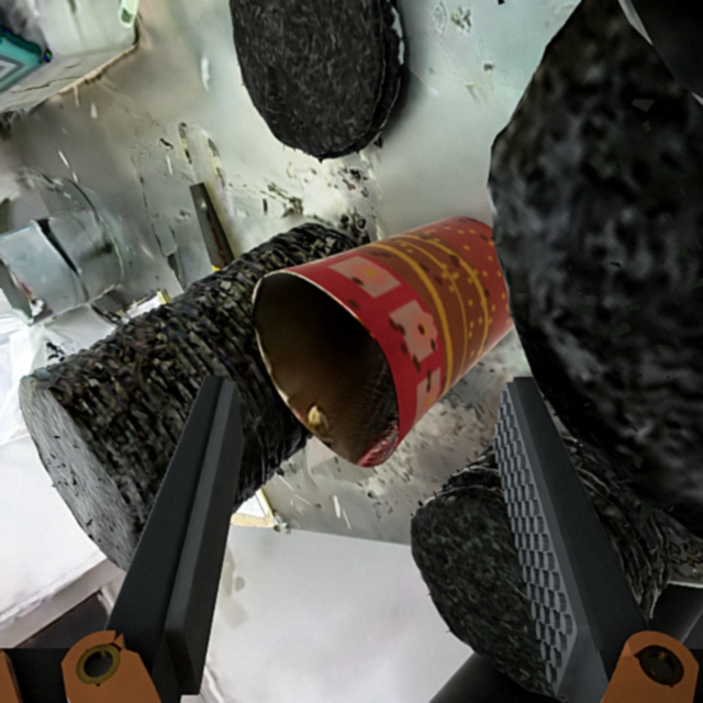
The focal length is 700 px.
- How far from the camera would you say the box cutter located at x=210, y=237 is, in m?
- ~0.929 meters
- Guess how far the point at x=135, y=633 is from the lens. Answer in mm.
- ~107 millimeters
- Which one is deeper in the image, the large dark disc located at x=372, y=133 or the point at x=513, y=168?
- the large dark disc located at x=372, y=133
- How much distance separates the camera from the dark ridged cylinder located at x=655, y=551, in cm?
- ~59.5 centimeters
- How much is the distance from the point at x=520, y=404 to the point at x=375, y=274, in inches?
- ~15.0 inches
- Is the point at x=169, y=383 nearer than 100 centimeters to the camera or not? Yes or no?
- yes
